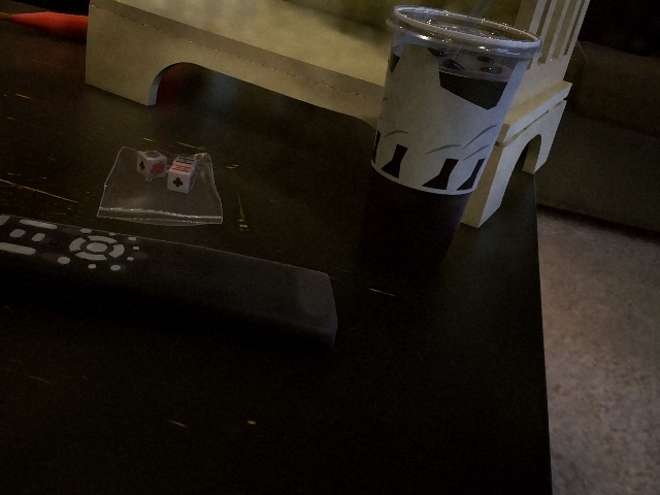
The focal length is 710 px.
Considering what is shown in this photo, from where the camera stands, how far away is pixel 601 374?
116.2 cm

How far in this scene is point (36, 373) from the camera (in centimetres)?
30.8

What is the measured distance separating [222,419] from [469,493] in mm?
108

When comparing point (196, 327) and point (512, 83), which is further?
point (512, 83)

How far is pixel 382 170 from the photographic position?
44.9cm

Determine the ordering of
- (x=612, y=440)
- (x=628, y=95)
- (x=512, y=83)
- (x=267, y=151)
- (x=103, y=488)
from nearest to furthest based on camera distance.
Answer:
(x=103, y=488)
(x=512, y=83)
(x=267, y=151)
(x=612, y=440)
(x=628, y=95)

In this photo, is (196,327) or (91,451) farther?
(196,327)

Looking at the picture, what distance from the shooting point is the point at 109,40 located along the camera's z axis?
0.676 meters

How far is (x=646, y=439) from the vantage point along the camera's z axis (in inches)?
40.29

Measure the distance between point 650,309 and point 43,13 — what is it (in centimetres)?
120.9

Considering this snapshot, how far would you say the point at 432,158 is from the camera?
1.397ft

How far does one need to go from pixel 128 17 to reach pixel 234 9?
124 mm

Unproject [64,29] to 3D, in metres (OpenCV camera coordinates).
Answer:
(-0.317, -0.261, 0.850)

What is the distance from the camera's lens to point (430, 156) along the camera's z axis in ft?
1.396

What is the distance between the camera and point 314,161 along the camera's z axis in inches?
24.81

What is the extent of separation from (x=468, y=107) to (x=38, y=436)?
280 mm

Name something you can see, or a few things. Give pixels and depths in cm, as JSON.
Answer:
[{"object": "plastic cup", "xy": [461, 104], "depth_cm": 40.8}, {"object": "orange badminton racket", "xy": [54, 21], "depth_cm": 84.3}, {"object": "black remote", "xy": [68, 262], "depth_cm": 33.9}]

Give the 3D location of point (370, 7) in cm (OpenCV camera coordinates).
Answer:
(4.6, -27.3, 81.1)
